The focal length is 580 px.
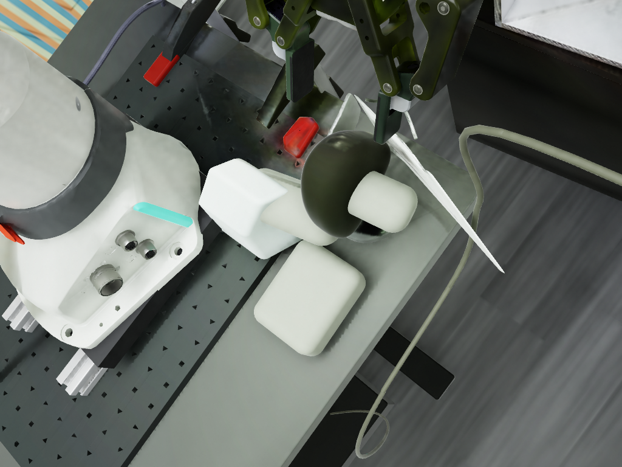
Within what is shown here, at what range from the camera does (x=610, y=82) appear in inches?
37.73

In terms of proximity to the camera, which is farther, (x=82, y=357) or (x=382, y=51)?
(x=82, y=357)

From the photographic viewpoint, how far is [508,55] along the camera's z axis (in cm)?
108.0

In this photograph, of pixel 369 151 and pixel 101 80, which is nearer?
pixel 369 151

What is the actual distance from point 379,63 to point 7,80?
0.234m

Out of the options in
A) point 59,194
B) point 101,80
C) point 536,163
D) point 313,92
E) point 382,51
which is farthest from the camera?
point 536,163

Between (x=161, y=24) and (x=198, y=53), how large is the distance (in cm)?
7.5

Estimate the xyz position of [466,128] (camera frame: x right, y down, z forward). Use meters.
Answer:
(0.074, -0.050, 0.279)

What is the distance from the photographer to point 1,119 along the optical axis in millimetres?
362

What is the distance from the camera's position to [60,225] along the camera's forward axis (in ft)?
1.488

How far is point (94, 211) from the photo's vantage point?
1.527 ft

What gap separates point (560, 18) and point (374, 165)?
2.419 feet

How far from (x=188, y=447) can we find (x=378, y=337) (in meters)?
0.209

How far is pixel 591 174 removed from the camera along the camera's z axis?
1.358 m

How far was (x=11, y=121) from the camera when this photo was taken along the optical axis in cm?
36.7

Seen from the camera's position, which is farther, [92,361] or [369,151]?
[92,361]

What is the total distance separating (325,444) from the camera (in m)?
1.294

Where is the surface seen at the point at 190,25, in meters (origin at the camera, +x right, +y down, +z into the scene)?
(-0.135, -0.233, 0.652)

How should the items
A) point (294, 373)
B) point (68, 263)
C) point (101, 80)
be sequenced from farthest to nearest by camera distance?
point (101, 80) → point (294, 373) → point (68, 263)

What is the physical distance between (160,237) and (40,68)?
0.185m

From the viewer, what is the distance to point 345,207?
412 mm

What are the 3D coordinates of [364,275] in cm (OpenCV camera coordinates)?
(5.0, 3.9, 54.4)

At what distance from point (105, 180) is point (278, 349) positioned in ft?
0.730
